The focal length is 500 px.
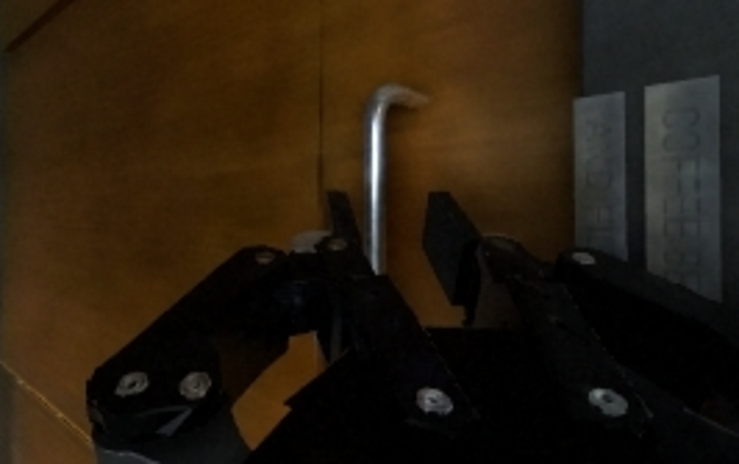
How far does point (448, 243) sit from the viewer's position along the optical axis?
0.154 m

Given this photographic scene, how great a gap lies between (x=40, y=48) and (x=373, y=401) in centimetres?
61.7

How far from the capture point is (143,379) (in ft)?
0.255

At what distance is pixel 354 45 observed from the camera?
234 mm

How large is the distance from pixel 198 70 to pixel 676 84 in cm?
26.5

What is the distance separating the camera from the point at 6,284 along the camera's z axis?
0.590m

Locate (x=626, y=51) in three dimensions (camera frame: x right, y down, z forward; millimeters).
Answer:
(67, -50, 147)

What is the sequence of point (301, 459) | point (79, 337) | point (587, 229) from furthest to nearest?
point (79, 337) → point (587, 229) → point (301, 459)

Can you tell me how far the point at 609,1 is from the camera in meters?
0.148

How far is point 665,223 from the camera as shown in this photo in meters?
0.143

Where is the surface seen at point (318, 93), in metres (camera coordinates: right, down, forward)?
(-0.028, -0.070, 0.246)

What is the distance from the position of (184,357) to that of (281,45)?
216 millimetres

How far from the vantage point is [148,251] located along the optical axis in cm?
35.4

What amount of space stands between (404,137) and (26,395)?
570 millimetres

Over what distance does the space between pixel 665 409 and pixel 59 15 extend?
592 mm

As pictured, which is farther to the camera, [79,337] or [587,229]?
[79,337]

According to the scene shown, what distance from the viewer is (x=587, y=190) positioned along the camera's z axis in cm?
15.4

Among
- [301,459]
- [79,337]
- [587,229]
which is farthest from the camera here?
[79,337]

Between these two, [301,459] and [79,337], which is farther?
[79,337]

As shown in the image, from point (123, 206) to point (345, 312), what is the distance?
344 millimetres

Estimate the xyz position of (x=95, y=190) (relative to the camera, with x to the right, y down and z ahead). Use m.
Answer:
(-0.247, -0.038, 0.414)

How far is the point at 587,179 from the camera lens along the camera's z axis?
15.4 centimetres
